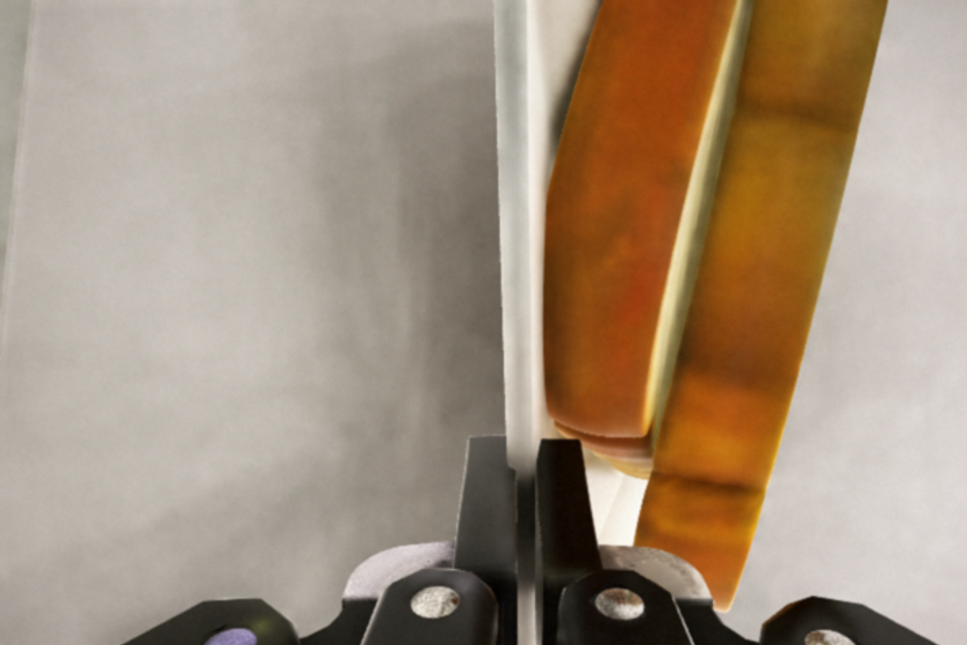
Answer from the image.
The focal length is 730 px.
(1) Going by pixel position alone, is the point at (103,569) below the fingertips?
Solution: Yes.
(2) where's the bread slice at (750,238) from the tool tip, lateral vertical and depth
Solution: Right 37 millimeters, up 38 millimeters, forward 17 millimeters.
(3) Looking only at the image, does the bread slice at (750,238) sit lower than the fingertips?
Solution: No.
